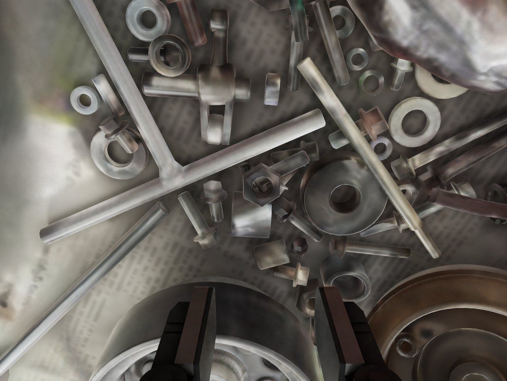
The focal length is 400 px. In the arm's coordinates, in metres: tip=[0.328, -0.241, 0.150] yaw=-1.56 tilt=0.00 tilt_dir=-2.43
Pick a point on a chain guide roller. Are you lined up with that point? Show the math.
Chain guide roller: at (338, 170)
Spot straight below the gripper: (262, 237)
Error right in the image ≈ 0.034 m
Error up in the image ≈ 0.033 m
Image right, in the arm's axes = (cos(yaw), sin(yaw)) = (cos(-1.56), sin(-1.56)) = (0.011, -1.000)
Image up, in the arm's axes = (-sin(yaw), cos(yaw)) = (1.000, 0.011)
Move = error right · image right + error up · image up = 0.034 · (0.011, -1.000) + 0.033 · (1.000, 0.011) = (0.033, -0.034) m
New position = tip + move = (0.328, -0.241) + (0.033, -0.034) = (0.361, -0.275) m
Length of the move = √(0.033² + (-0.034)²) = 0.047 m
Lined up (within 0.02 m)? 0.047 ≥ 0.02, so no
